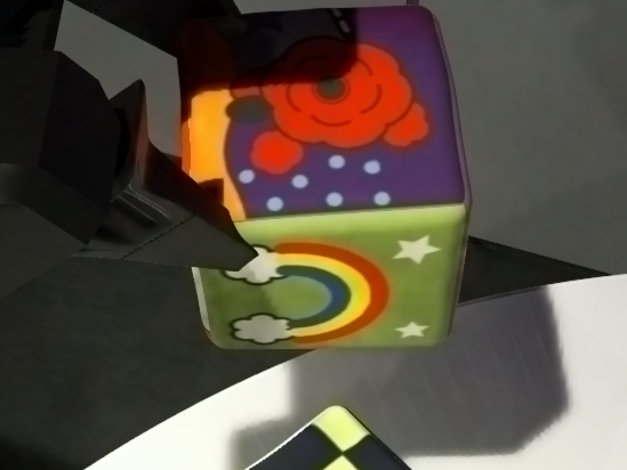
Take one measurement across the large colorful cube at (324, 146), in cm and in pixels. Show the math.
Real size ≈ 10.2 cm
Edges: (318, 8), (335, 348)
Apparent size = √((335 − 318)² + (348 − 8)²) = 340 px
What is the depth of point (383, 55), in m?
0.349
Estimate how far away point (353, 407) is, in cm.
54.2
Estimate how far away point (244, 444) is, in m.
0.533
